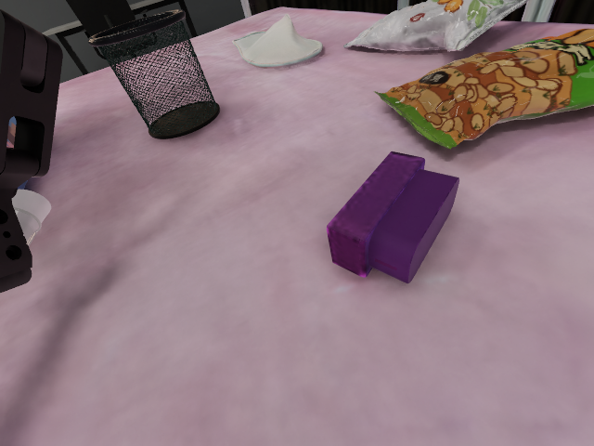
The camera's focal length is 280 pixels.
Please report the distance between the lens and the black mesh holder located at (97, 41). Tell me briefly. Answer: It's roughly 23.1cm from the lens.
How far is the purple block located at (387, 200) from me, looking through this camera? Tell me briefly. Answer: I'd estimate 12.6cm.
Depth to the white snack bag located at (416, 35), please. Tell me briefly. Answer: Approximately 30.5cm.
In terms of distance to the camera, which is greater: the point at (296, 242) or the point at (279, 109)? Tell me briefly. Answer: I'd go with the point at (279, 109).
From the point at (344, 168), how far is the black mesh holder located at (97, 41)? Tell me briefly. Answer: I'd say 23.2cm.
